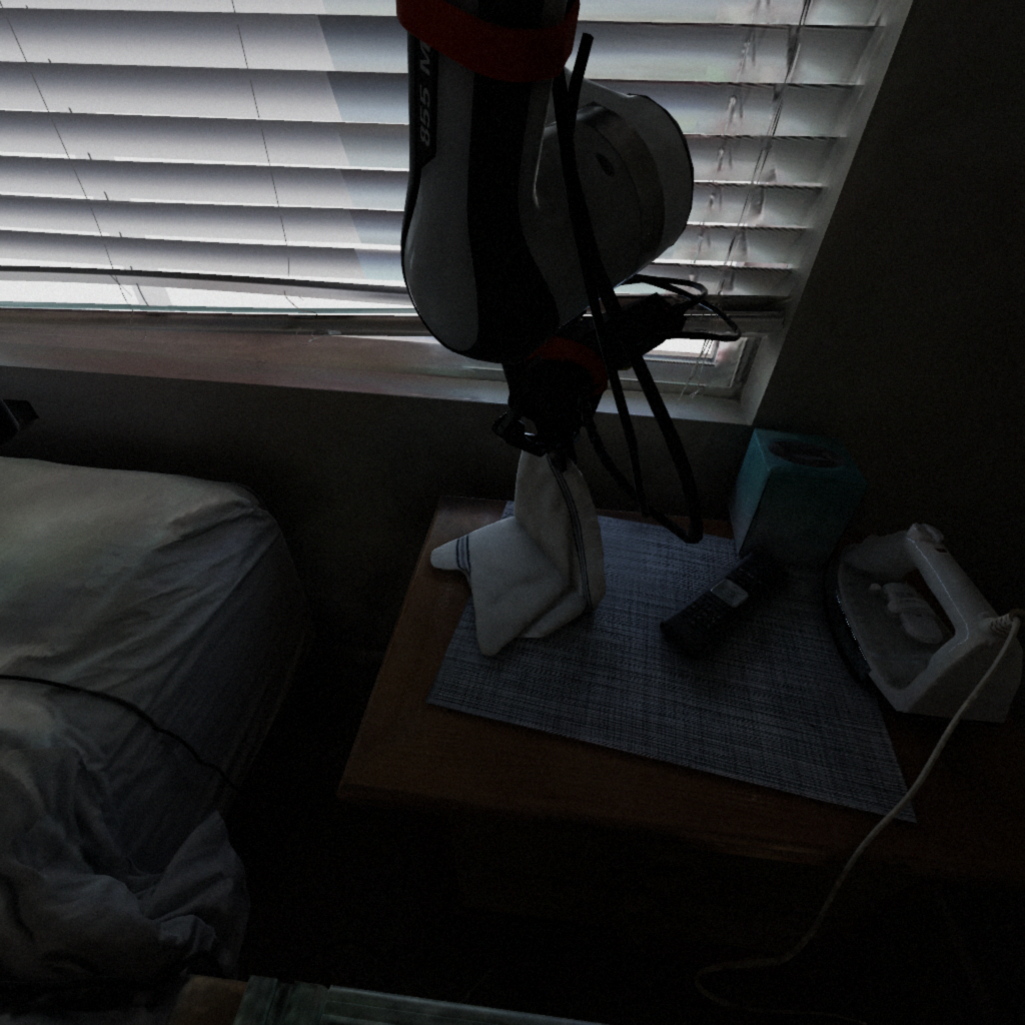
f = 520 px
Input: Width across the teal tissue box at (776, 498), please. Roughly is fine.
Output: 16 centimetres
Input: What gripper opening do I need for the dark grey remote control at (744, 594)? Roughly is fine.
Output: 5 centimetres
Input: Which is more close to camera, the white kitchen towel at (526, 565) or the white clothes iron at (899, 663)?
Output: the white clothes iron
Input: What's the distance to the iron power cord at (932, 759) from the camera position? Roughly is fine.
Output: 39 centimetres
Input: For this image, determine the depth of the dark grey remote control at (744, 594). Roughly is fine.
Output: 60 centimetres
